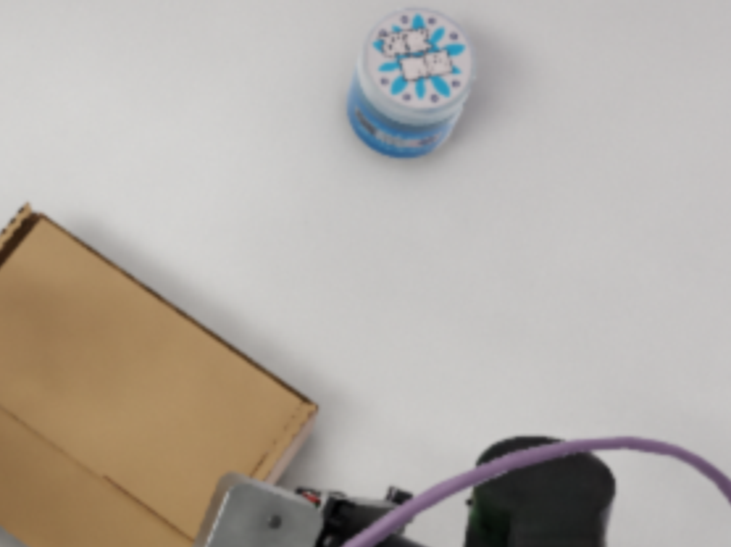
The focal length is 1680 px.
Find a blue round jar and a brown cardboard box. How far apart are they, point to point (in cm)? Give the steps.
Blue round jar: at (427, 135), depth ≈ 93.8 cm
Brown cardboard box: at (51, 458), depth ≈ 84.0 cm
Gap across the image ≈ 25.3 cm
Depth gap = 93.8 - 84.0 = 9.8 cm
Distance = sqrt(gap across the image^2 + depth gap^2) = sqrt(25.3^2 + 9.8^2) = 27.1 cm
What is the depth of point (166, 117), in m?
0.96
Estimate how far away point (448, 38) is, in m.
0.92
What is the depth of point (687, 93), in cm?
101.2
